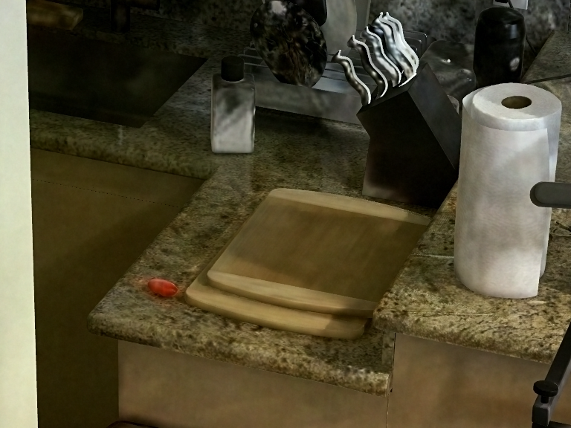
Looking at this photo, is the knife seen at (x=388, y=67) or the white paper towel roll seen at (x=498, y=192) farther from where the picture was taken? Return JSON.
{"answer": "knife"}

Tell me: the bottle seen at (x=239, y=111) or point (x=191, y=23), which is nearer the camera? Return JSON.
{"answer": "bottle seen at (x=239, y=111)"}

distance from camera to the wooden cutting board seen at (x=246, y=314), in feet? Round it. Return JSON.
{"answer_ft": 11}

